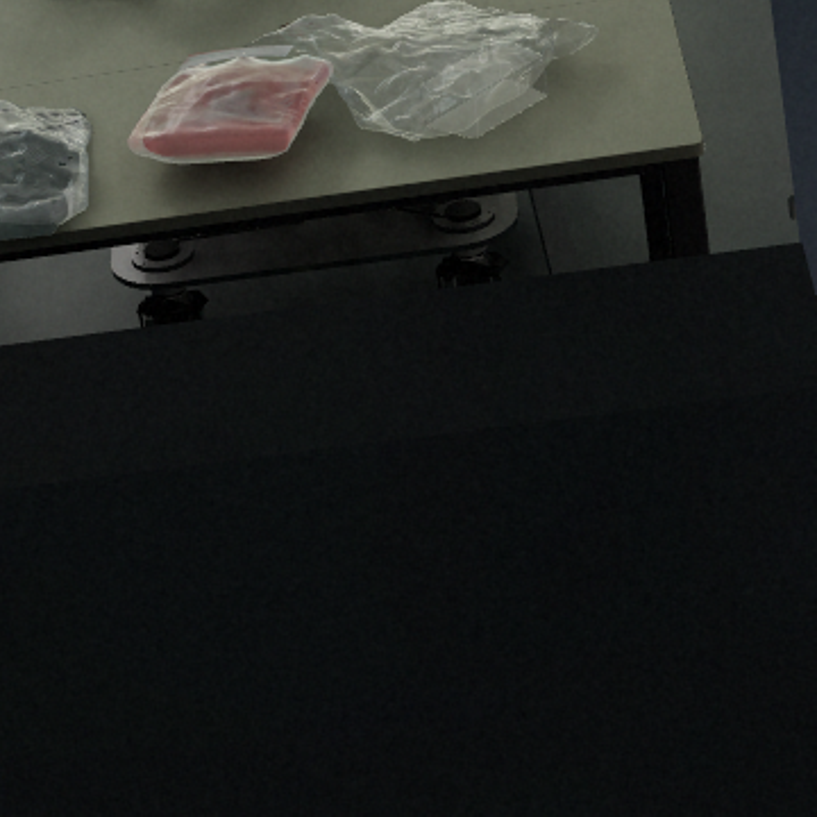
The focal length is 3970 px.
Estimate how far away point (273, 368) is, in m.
4.053
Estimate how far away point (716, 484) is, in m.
3.892
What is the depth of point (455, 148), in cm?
443.2
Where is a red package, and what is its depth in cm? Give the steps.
Position in the image: (241, 96)
Endpoints: (145, 110), (315, 99)
Apparent span = √((315 − 145)² + (110 − 99)²) = 170 px
Real span ≈ 19.8 cm
Distance = focal length × real span / apparent span = 3970 × 19.8 / 170 = 462.4 cm
